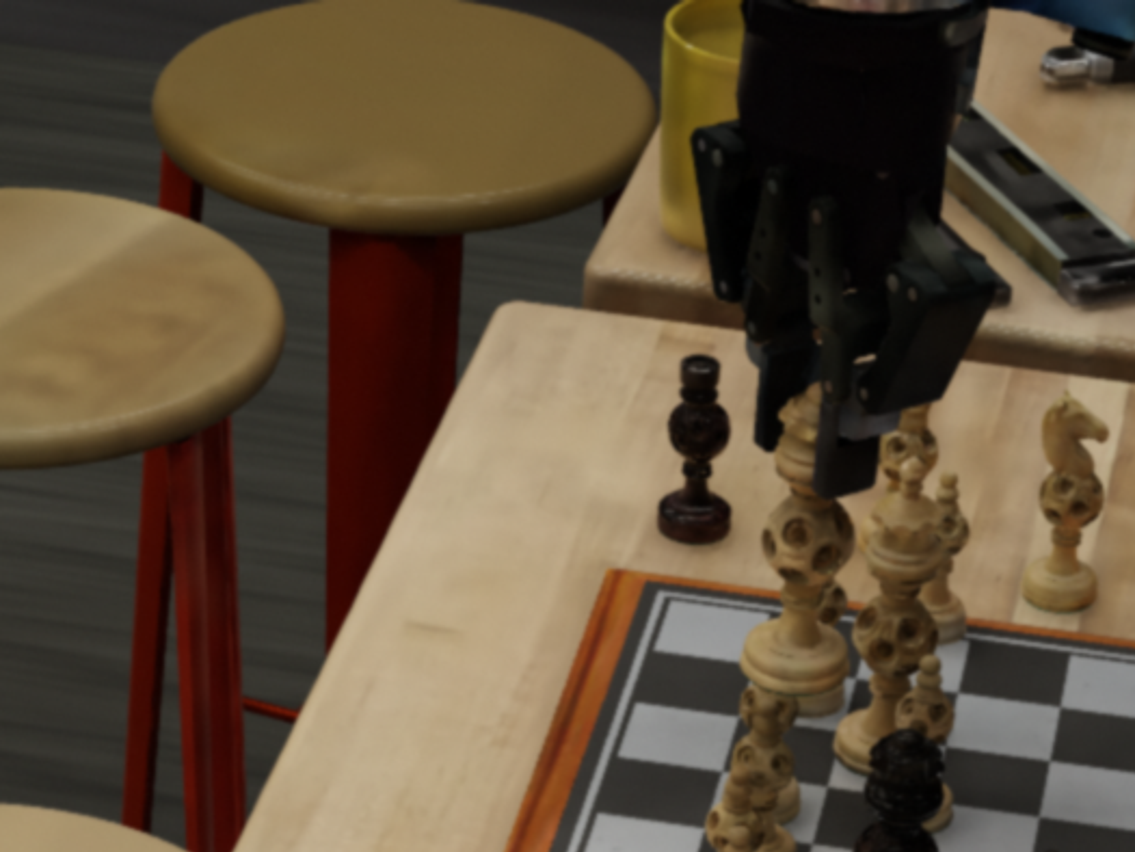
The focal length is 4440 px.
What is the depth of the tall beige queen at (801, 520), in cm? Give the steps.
Real size ≈ 10.6 cm
Edge pixels: (792, 696), (808, 389)
Size in pixels = √((808 - 792)² + (696 - 389)²) = 307 px
Depth = focal length · real size / size in pixels = 4440 · 10.6 / 307 = 153.3 cm
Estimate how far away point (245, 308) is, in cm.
267.6
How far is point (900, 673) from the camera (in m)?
1.636
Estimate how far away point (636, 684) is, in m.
1.700
